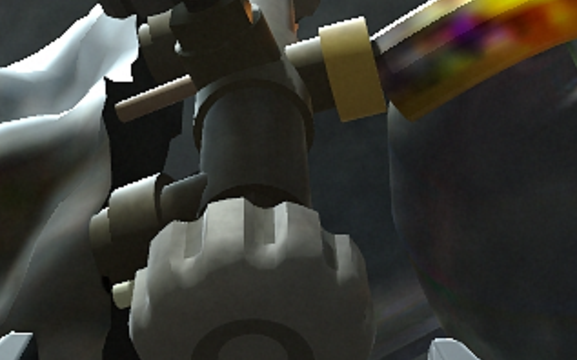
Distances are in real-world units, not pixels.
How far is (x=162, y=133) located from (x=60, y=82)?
0.03 m

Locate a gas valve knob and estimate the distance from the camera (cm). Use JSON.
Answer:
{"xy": [224, 295], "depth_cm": 10.6}

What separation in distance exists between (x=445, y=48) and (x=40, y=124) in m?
0.07

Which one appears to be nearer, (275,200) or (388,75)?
(275,200)

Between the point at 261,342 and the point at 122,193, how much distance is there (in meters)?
0.04

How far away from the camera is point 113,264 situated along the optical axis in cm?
13.4

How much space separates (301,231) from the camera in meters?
0.11

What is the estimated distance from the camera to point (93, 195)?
0.14 metres

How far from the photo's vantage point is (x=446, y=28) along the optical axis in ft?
0.51

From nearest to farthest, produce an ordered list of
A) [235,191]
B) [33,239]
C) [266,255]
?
[266,255] < [235,191] < [33,239]

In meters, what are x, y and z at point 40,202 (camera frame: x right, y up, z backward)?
(-0.040, -0.004, -0.156)

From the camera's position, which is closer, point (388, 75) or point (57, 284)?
point (57, 284)

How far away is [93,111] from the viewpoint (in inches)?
6.24

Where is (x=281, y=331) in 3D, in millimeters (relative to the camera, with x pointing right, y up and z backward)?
(-1, -17, -110)

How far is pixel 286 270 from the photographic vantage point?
0.11m

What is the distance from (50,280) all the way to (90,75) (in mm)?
66

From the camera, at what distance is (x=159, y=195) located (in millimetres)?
135

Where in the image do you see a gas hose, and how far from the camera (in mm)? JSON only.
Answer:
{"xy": [568, 2], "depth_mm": 153}

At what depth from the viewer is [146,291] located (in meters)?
0.12
